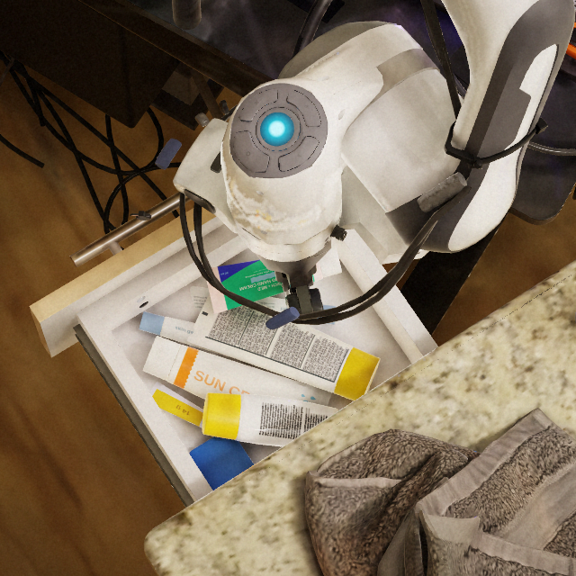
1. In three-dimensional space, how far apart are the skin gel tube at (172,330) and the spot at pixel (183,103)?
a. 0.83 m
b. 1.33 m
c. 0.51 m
a
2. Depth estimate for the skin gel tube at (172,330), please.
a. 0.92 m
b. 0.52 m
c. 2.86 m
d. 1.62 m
d
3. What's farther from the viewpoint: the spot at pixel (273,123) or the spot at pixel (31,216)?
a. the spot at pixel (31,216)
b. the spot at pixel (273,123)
a
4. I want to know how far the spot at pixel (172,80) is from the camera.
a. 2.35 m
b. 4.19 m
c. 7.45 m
a
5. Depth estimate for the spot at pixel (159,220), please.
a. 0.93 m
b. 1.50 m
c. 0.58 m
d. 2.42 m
d
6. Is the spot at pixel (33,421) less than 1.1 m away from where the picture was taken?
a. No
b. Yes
a
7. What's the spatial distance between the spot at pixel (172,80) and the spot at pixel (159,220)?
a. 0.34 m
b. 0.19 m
b
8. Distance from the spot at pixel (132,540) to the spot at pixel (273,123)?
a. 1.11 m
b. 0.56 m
a
